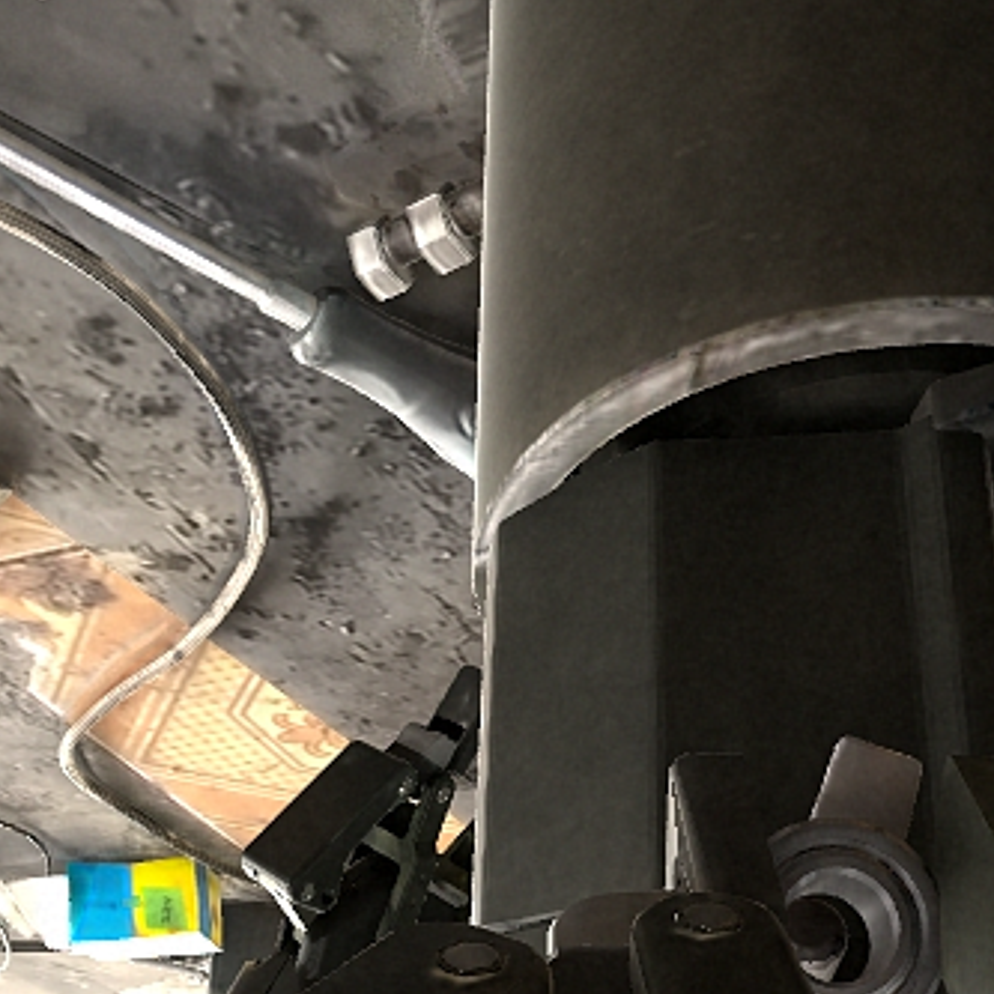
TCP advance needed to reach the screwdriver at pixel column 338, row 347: 0.280 meters.
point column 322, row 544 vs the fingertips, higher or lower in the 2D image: Higher.
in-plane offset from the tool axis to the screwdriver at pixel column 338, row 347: 0.085 meters left, 0.014 meters up.
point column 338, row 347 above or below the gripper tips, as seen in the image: Above.
